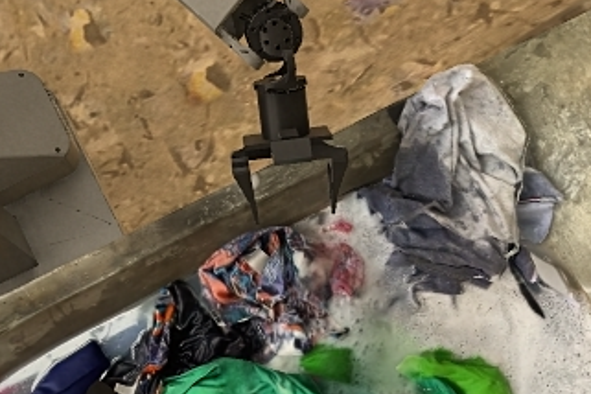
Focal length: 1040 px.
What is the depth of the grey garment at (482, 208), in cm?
142.4
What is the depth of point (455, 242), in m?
1.400
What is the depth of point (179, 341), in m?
1.389
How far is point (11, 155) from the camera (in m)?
2.067
